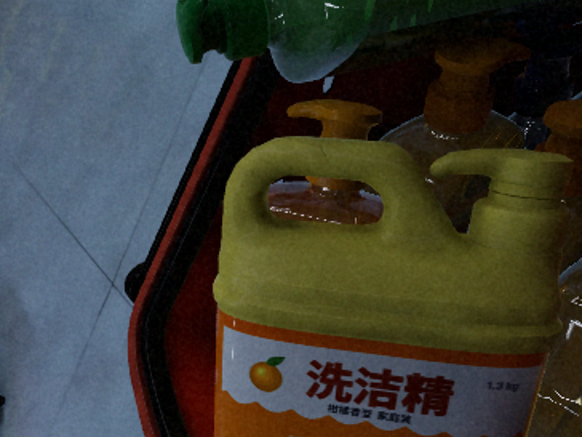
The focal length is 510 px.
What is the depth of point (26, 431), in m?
1.31
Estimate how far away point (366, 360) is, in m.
0.20
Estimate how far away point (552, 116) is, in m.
0.26
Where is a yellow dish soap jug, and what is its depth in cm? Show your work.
Pixel: (368, 364)
Opposite edges: (215, 353), (538, 394)
Span in pixels = sqrt((538 - 215)**2 + (394 - 353)**2) = 326 px
Real span ~ 13.4 cm
Depth = focal length * real span / span in pixels = 510 * 13.4 / 326 = 21.0 cm
